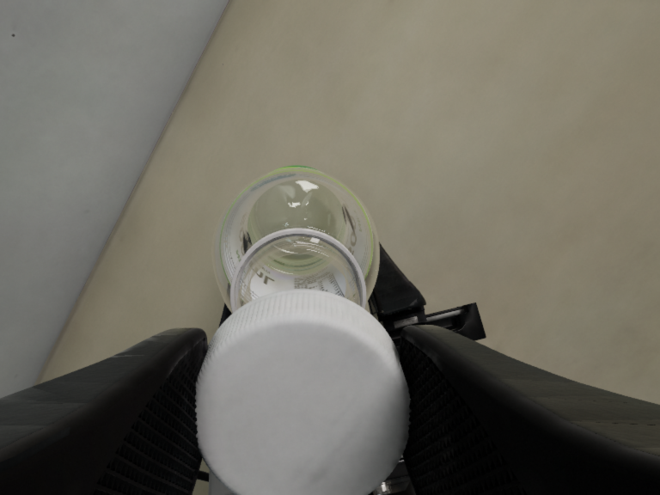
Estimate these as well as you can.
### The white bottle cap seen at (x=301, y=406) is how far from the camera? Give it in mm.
79mm.

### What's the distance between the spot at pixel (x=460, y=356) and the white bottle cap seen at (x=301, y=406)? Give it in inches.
1.2in.

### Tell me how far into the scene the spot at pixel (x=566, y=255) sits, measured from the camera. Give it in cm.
31.2cm.

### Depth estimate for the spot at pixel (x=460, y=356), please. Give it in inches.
2.5in.

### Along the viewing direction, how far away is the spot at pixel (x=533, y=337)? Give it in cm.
32.3cm.

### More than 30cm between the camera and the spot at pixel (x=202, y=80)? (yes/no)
Yes.

